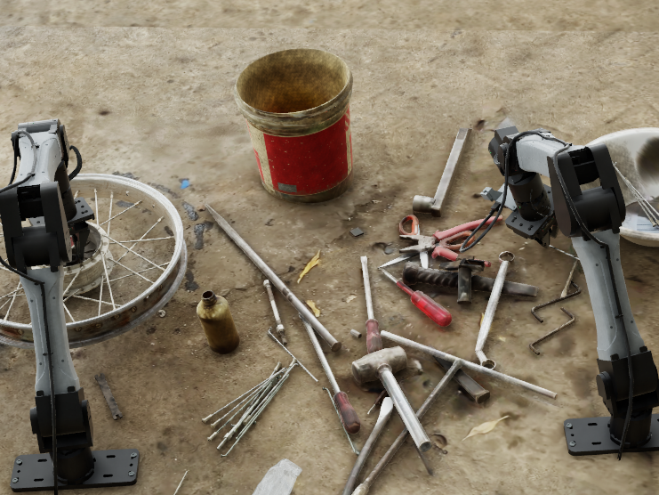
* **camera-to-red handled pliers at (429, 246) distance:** 8.3 ft
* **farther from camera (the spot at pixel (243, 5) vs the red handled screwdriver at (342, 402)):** the spot at pixel (243, 5)
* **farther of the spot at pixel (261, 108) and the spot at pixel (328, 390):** the spot at pixel (261, 108)
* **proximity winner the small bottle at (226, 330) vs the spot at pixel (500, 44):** the small bottle at (226, 330)
